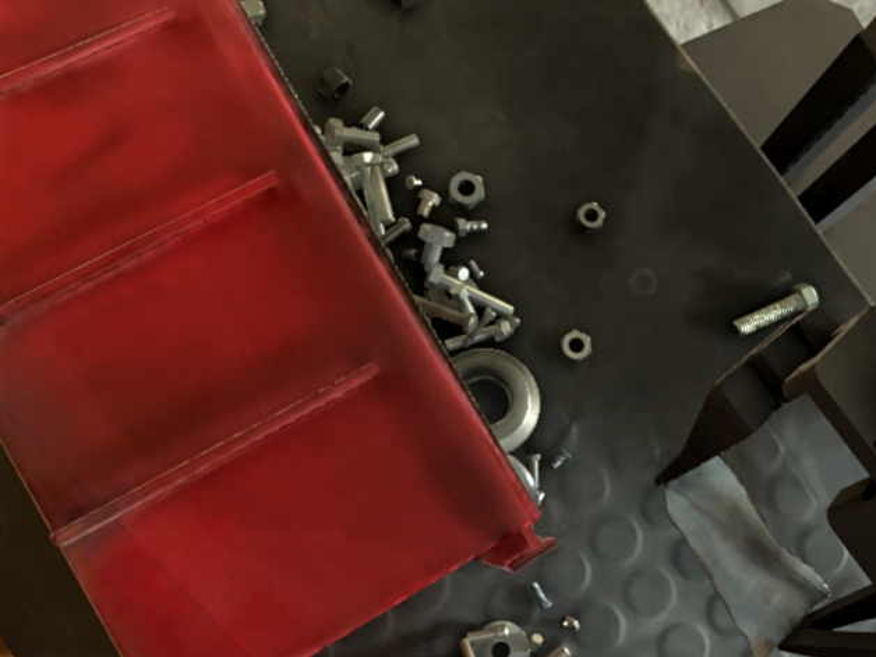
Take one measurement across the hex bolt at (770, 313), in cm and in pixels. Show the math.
Actual size ~ 4.5 cm
Edges: (733, 332), (815, 291)
Size in the image = sqrt((815 - 733)**2 + (332 - 291)**2) = 92 px
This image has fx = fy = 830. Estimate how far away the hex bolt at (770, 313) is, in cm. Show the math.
Depth = focal length * actual size / size in the image = 830 * 4.5 / 92 = 40.6 cm
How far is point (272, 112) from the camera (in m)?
0.26
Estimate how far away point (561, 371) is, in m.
0.40
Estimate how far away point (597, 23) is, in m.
0.43
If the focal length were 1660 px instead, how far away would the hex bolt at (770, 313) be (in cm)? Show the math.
Depth = focal length * actual size / size in the image = 1660 * 4.5 / 92 = 81.2 cm
